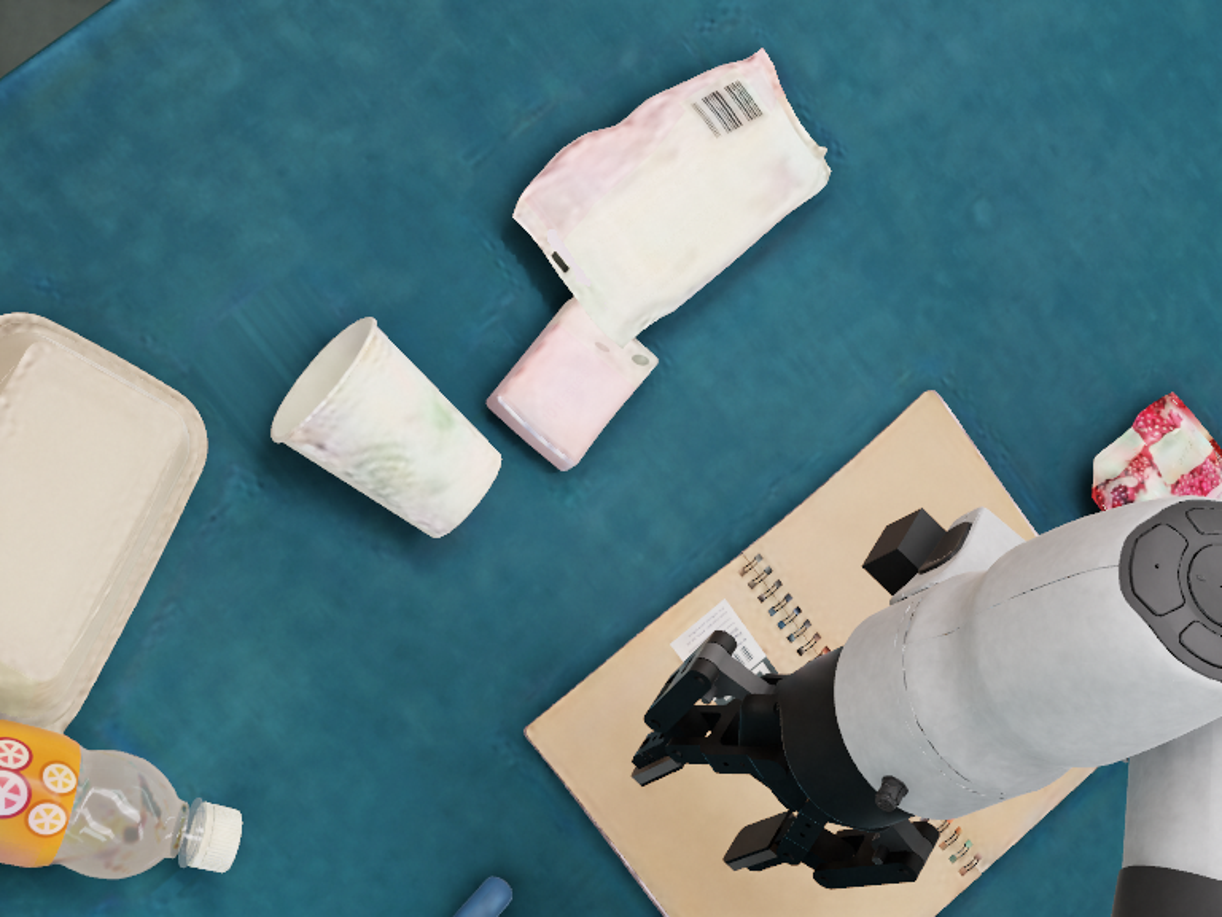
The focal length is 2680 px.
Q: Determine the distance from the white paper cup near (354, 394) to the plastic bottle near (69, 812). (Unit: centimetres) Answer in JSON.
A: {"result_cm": 23}
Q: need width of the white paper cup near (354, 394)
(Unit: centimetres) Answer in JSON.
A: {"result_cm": 6}
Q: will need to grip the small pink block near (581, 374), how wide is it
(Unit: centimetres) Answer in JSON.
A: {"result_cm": 5}
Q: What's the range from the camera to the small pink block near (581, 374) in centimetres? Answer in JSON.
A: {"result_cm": 134}
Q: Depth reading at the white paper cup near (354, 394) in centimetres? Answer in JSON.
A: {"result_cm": 124}
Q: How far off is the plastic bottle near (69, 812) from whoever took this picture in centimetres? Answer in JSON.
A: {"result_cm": 117}
